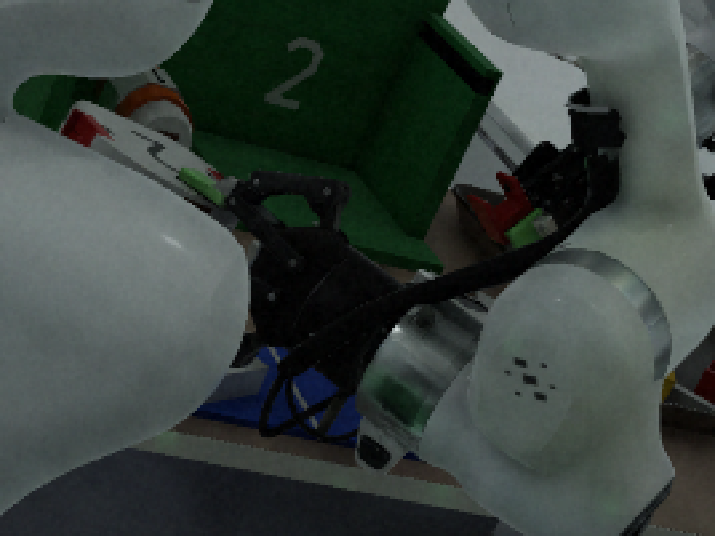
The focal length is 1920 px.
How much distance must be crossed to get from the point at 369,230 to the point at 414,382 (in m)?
0.58

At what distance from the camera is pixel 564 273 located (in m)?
1.06

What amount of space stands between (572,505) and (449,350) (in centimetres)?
11.3

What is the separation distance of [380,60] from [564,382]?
2.593 ft

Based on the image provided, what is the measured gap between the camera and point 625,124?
109.1 centimetres

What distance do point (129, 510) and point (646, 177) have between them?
1.96 metres

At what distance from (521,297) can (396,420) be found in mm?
130

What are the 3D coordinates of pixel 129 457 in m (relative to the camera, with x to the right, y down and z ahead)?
(-0.366, 0.304, 3.100)

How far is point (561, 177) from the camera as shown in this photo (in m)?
1.64

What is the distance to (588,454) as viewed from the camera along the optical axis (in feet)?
3.52

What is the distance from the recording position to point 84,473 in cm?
299.4

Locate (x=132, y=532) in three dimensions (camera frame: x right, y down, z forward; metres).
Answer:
(-0.338, 0.396, 2.902)

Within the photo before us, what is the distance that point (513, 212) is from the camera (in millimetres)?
1613

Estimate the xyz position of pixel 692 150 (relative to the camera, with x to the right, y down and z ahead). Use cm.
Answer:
(18.9, -6.6, 109.2)

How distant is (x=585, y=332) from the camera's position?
3.387 ft

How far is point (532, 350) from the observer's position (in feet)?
3.42

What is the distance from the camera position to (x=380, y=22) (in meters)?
1.76

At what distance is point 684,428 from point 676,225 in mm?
541
